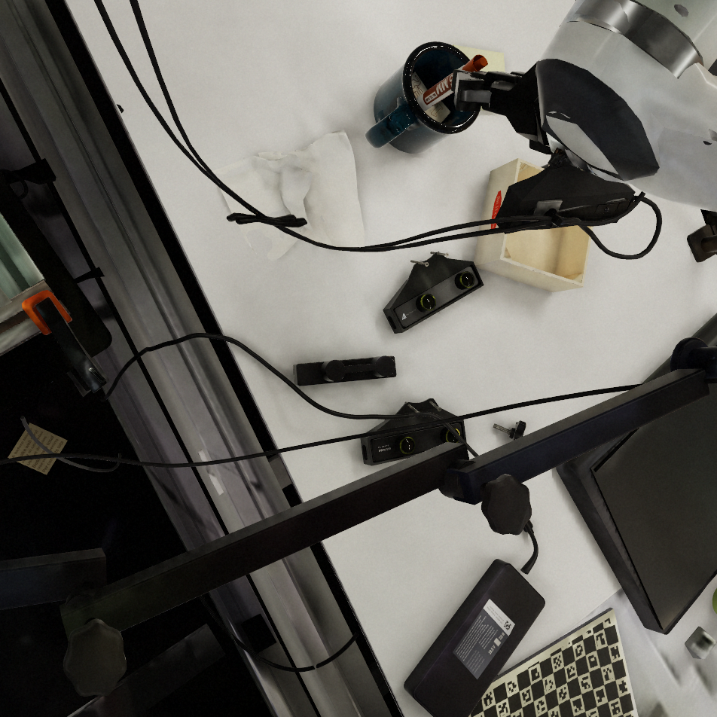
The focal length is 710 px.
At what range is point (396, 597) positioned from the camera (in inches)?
34.03

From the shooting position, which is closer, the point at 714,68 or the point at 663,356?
the point at 663,356

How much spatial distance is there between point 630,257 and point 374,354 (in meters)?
0.32

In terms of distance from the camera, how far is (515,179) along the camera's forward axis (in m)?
0.88

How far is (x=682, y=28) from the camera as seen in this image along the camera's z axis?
0.41 meters

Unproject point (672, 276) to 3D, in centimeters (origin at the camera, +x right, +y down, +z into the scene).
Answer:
(47.4, -12.3, 106.5)

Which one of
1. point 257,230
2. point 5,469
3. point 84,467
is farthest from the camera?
point 5,469

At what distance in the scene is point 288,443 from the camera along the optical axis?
815 mm

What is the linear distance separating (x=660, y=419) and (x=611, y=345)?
124 millimetres

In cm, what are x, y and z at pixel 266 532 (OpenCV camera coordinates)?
(-5.1, 9.7, 39.7)

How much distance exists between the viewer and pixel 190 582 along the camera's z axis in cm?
37.9

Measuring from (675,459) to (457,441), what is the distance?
1.209 feet

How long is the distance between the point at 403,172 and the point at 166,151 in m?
0.29

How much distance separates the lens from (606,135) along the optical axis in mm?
439

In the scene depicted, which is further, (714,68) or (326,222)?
(714,68)

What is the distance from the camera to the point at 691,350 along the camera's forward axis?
1.767ft

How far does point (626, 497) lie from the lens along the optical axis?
974mm

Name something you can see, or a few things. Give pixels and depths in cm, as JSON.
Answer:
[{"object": "black cable", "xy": [254, 354], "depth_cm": 79.3}, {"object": "black power adapter", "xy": [435, 687], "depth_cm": 84.5}]
